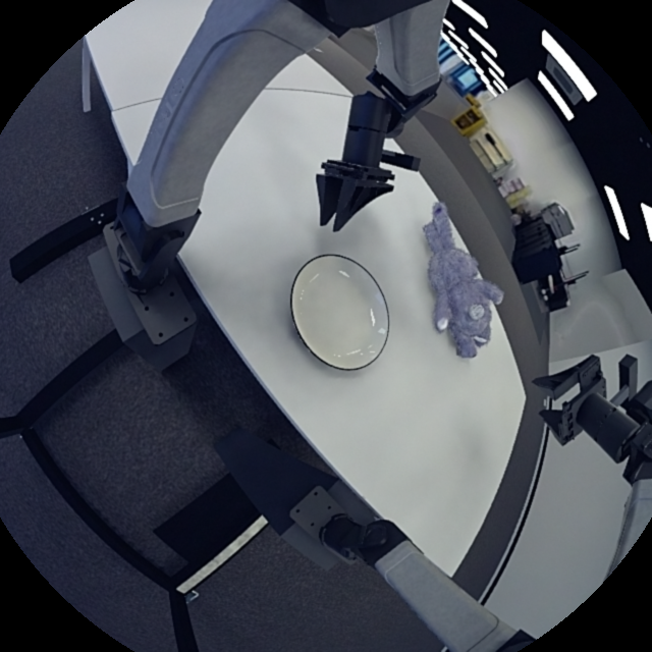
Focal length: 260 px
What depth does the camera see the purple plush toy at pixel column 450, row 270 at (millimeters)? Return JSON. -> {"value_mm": 511}
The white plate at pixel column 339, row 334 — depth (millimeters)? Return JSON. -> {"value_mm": 401}
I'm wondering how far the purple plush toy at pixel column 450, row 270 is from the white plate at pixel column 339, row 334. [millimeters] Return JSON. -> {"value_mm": 303}
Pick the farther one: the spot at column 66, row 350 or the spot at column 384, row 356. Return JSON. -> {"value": "spot at column 66, row 350"}
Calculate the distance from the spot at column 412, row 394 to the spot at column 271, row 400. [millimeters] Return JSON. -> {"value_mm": 750}
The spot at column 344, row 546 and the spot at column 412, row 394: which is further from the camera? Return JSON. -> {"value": "spot at column 412, row 394"}
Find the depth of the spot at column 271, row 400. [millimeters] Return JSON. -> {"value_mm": 1078}
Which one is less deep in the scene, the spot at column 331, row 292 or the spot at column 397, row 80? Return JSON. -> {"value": "spot at column 397, row 80"}
